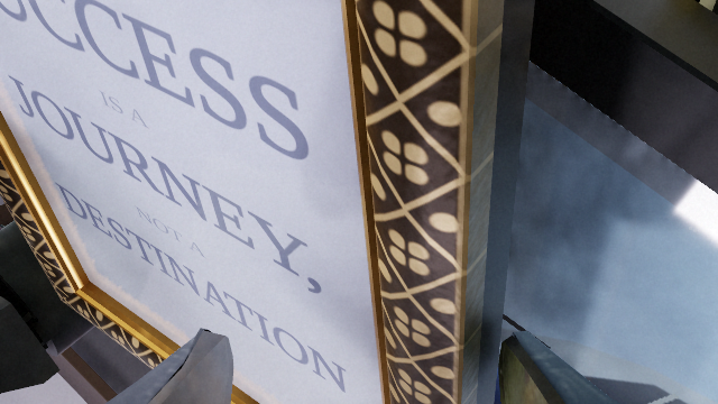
how much deeper in the frame is the spot at pixel x=298, y=279 than the spot at pixel x=433, y=258
5.2 cm
Depth comparison between the spot at pixel x=319, y=227 and the spot at pixel x=674, y=108: which is farther?
The spot at pixel x=319, y=227
For this image, determine the depth of the spot at pixel x=17, y=75.
20.1 cm
Which sits closer to the camera, the spot at pixel x=440, y=109 or the spot at pixel x=85, y=118, in this frame?
The spot at pixel x=440, y=109
